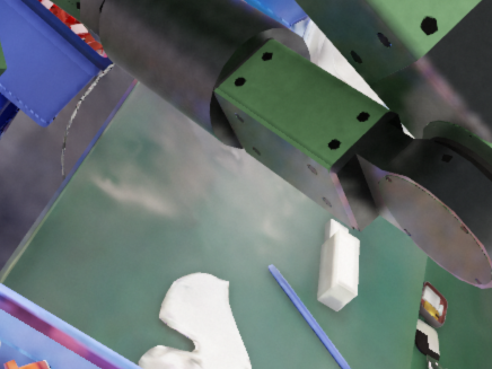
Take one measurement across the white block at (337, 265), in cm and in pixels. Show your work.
Actual span ≈ 4.0 cm
Opposite edges: (319, 264), (358, 267)
Apparent span = √((358 − 319)² + (267 − 264)²) = 39 px
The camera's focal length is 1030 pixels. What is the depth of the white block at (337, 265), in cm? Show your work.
Depth = focal length × actual span / apparent span = 1030 × 4.0 / 39 = 105.6 cm
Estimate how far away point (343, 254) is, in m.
1.00
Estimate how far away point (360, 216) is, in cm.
42.7
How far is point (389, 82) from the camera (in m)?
0.40
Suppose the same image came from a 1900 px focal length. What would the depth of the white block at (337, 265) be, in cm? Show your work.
Depth = focal length × actual span / apparent span = 1900 × 4.0 / 39 = 194.9 cm
